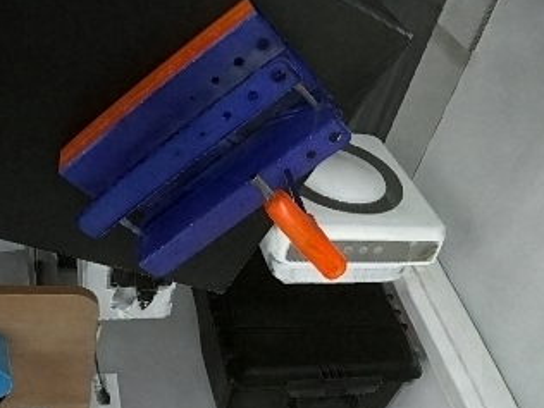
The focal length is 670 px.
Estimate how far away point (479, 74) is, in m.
1.645
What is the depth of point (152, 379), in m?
1.691
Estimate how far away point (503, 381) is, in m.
1.543
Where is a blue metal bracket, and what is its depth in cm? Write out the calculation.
Location: (205, 107)
Edges: (89, 235), (304, 63)
Size in pixels = √((304 − 89)² + (235 − 63)²) = 275 px
Physical size ≈ 19.5 cm
Distance from the camera = focal length × physical size / size in pixels = 670 × 19.5 / 275 = 47.5 cm
